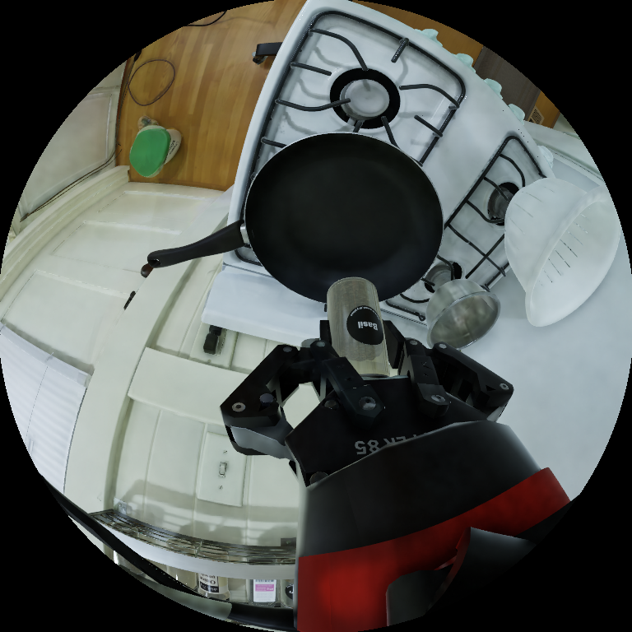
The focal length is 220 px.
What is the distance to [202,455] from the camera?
0.871 feet

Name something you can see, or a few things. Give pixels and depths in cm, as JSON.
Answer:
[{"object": "stove", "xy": [481, 253], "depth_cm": 33.2}, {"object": "white colander", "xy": [547, 304], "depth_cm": 24.0}, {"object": "metal bowl", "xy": [472, 316], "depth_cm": 41.8}, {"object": "green lidded container", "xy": [147, 148], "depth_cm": 64.5}, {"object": "black frying pan", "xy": [313, 220], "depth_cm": 30.0}]

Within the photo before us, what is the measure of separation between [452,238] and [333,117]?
315mm

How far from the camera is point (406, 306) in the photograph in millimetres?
506

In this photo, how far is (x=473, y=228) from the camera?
341 millimetres

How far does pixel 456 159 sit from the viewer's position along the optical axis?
228 mm

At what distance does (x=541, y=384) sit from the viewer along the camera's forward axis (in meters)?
0.274

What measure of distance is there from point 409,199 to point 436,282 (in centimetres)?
25.8

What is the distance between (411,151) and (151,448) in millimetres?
621

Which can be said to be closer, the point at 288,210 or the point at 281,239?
the point at 288,210

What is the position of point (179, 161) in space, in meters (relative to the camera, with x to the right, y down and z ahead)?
(-0.794, -0.900, 0.881)

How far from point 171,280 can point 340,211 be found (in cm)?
39.9

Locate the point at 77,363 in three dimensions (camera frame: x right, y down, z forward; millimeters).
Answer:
(-614, 122, 314)

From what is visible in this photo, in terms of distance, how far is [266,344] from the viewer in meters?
0.443

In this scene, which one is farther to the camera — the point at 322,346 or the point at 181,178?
the point at 181,178

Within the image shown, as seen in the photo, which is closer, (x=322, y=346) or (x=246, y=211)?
(x=322, y=346)

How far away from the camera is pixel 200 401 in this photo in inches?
11.98

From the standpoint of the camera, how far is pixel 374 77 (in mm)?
190
